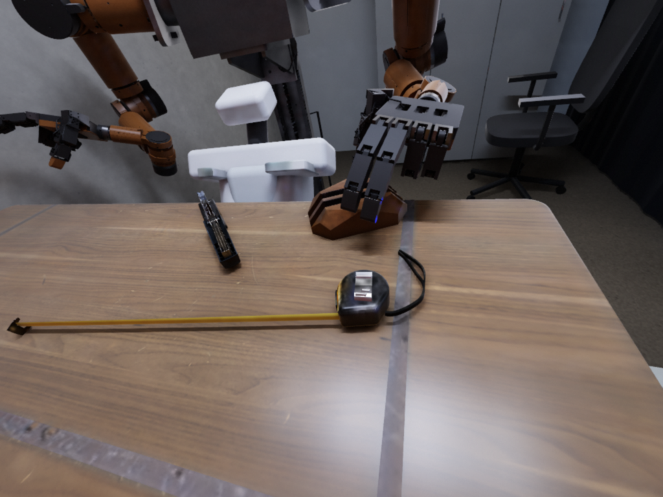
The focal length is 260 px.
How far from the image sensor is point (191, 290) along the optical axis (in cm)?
41.0

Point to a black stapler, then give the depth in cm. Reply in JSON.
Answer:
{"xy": [220, 239], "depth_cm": 46.6}

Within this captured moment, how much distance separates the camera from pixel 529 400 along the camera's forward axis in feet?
0.760

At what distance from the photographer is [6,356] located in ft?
1.209

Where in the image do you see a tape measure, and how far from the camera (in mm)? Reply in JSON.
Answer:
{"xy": [370, 292], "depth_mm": 302}

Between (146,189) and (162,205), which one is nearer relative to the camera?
(162,205)

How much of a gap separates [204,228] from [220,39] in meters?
0.598

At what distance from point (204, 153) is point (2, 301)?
2.084 ft

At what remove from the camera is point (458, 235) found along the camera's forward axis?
1.342 ft

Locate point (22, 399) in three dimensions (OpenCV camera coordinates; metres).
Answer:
(-0.369, 0.181, 0.313)

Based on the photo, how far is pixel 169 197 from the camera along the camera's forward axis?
1.427 meters

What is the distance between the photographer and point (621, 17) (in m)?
1.280

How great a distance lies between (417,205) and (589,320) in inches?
11.27

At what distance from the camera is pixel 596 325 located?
0.891ft

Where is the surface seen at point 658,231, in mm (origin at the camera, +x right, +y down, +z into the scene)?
(1807, -91, 1447)

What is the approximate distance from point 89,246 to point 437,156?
717 millimetres

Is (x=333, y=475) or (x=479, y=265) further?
(x=479, y=265)

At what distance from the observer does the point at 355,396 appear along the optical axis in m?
0.257

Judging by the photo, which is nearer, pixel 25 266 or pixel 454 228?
pixel 454 228
